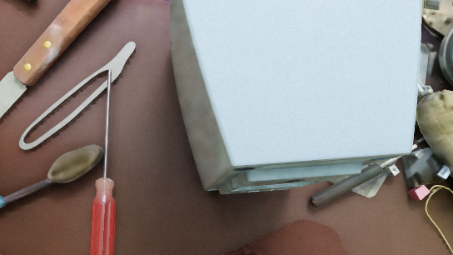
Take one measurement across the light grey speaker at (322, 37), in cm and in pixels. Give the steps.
True size ≈ 11.1 cm
Edge pixels: (171, 49), (421, 30)
Size in pixels = √((421 − 171)² + (49 − 30)²) = 251 px
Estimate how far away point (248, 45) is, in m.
0.149
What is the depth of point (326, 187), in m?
0.296
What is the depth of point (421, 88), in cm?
28.5
